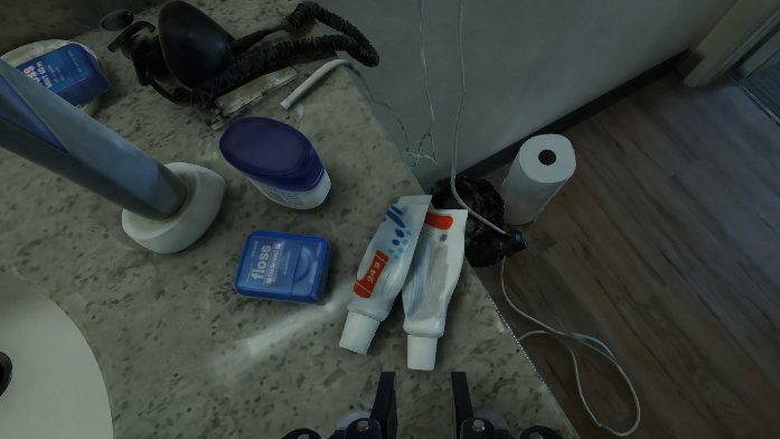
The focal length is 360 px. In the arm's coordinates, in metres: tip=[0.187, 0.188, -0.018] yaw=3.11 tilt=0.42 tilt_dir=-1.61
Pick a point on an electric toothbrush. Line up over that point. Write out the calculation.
Electric toothbrush: pixel (116, 180)
Spot straight below the gripper: (424, 382)
Offset right in the picture ≈ -0.152 m
Offset up in the picture ≈ 0.096 m
Picture right, in the arm's axes = (cos(yaw), sin(yaw)) = (cos(3.11), sin(3.11)) = (-1.000, 0.032)
Picture up, in the arm's axes = (-sin(yaw), cos(yaw)) = (-0.032, -1.000)
Move = offset right × picture right + offset up × picture up = -0.152 × (-1.000, 0.032) + 0.096 × (-0.032, -1.000) = (0.149, -0.101) m
Goal = tip + move = (0.187, 0.188) + (0.149, -0.101) = (0.336, 0.087) m
Distance to move = √(0.149² + (-0.101)²) = 0.180 m
Lined up before the move (within 0.02 m)? 0.180 ≥ 0.02, so no
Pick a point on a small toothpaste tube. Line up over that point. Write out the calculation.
Small toothpaste tube: pixel (392, 257)
Spot straight below the gripper: (424, 382)
Offset right in the picture ≈ -0.019 m
Offset up in the picture ≈ 0.069 m
Picture right, in the arm's axes = (cos(yaw), sin(yaw)) = (cos(3.11), sin(3.11)) = (-1.000, 0.032)
Picture up, in the arm's axes = (-sin(yaw), cos(yaw)) = (-0.032, -1.000)
Move = offset right × picture right + offset up × picture up = -0.019 × (-1.000, 0.032) + 0.069 × (-0.032, -1.000) = (0.017, -0.070) m
Goal = tip + move = (0.187, 0.188) + (0.017, -0.070) = (0.204, 0.118) m
Distance to move = √(0.017² + (-0.070)²) = 0.072 m
Lined up before the move (within 0.02 m)? 0.072 ≥ 0.02, so no
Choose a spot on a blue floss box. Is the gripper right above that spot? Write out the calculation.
Blue floss box: pixel (265, 254)
Spot straight below the gripper: (424, 382)
Offset right in the picture ≈ -0.096 m
Offset up in the picture ≈ 0.072 m
Picture right, in the arm's axes = (cos(yaw), sin(yaw)) = (cos(3.11), sin(3.11)) = (-1.000, 0.032)
Picture up, in the arm's axes = (-sin(yaw), cos(yaw)) = (-0.032, -1.000)
Move = offset right × picture right + offset up × picture up = -0.096 × (-1.000, 0.032) + 0.072 × (-0.032, -1.000) = (0.094, -0.075) m
Goal = tip + move = (0.187, 0.188) + (0.094, -0.075) = (0.281, 0.113) m
Distance to move = √(0.094² + (-0.075)²) = 0.120 m
Lined up (within 0.02 m)? 0.120 ≥ 0.02, so no
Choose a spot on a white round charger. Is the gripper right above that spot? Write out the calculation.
White round charger: pixel (168, 236)
Spot straight below the gripper: (424, 382)
Offset right in the picture ≈ -0.155 m
Offset up in the picture ≈ 0.081 m
Picture right, in the arm's axes = (cos(yaw), sin(yaw)) = (cos(3.11), sin(3.11)) = (-1.000, 0.032)
Picture up, in the arm's axes = (-sin(yaw), cos(yaw)) = (-0.032, -1.000)
Move = offset right × picture right + offset up × picture up = -0.155 × (-1.000, 0.032) + 0.081 × (-0.032, -1.000) = (0.152, -0.086) m
Goal = tip + move = (0.187, 0.188) + (0.152, -0.086) = (0.339, 0.102) m
Distance to move = √(0.152² + (-0.086)²) = 0.175 m
Lined up (within 0.02 m)? 0.175 ≥ 0.02, so no
